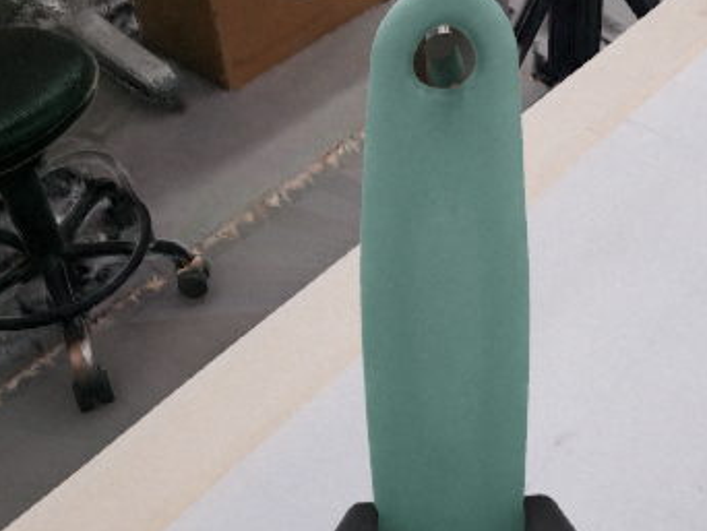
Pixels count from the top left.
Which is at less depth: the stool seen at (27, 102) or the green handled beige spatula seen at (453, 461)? green handled beige spatula
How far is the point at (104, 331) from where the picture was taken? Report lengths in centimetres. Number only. 149.4
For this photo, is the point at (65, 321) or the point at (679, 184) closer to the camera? point at (679, 184)
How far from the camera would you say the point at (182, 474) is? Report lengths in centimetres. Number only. 56.7
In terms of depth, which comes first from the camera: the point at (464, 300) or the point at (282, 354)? point at (464, 300)
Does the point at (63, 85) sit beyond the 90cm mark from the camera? Yep
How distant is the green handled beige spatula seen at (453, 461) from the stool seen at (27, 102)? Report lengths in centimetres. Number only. 120.1
